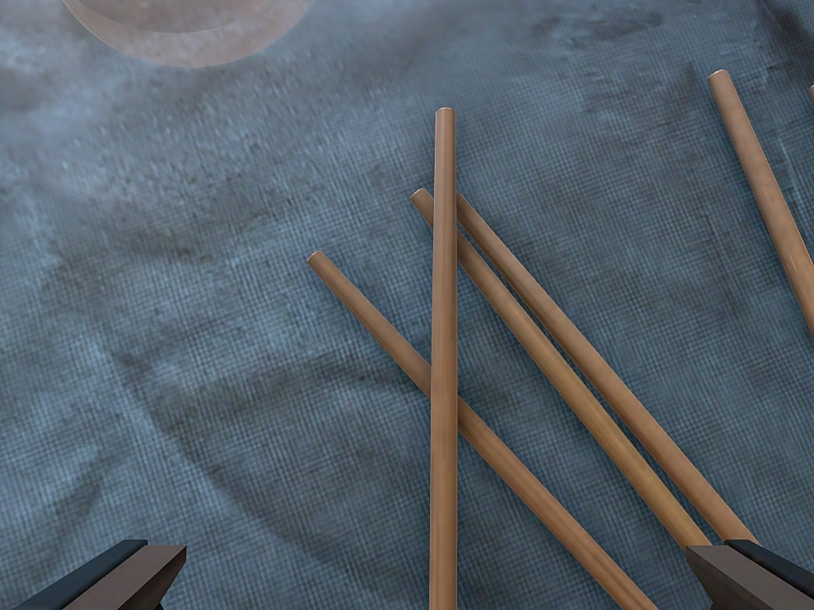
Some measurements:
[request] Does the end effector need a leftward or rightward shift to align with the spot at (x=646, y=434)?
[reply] For the spot at (x=646, y=434), it's right.
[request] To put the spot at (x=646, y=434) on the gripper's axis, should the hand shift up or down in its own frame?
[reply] Go up.
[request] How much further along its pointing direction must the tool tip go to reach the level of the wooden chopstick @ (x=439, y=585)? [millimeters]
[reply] Roughly 14 millimeters.
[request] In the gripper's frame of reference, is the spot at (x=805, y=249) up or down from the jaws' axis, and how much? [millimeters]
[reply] Go 72 millimeters up.
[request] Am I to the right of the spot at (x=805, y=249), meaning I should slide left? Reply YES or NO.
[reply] NO
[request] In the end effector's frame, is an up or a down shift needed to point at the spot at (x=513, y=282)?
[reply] Move the gripper up.
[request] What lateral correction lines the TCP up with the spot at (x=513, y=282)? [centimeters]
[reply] For the spot at (x=513, y=282): 2.3 centimeters right.
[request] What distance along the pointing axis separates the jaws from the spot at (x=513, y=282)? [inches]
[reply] 1.0 inches forward.
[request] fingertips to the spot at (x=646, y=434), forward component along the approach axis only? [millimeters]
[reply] 23 millimeters in the pointing direction.
